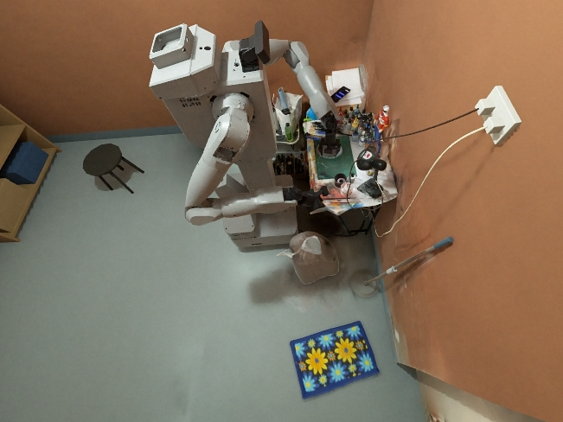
Give the depth of the blue flower mat @ (325,354) relative to the camera.
A. 1.78 metres B. 1.10 metres
=> A.
Find which of the long pole @ (361,281) and the white bag @ (293,104) lies farther from the camera.
A. the white bag B. the long pole
=> A.
The black desk lamp @ (374,193) and the brownish container @ (310,267): which is further from the camera?
A. the brownish container B. the black desk lamp
=> A.
What distance separates the long pole @ (361,281) from the black desk lamp @ (374,193)?
A. 0.80 metres B. 0.42 metres C. 0.23 metres D. 1.49 metres
=> A.
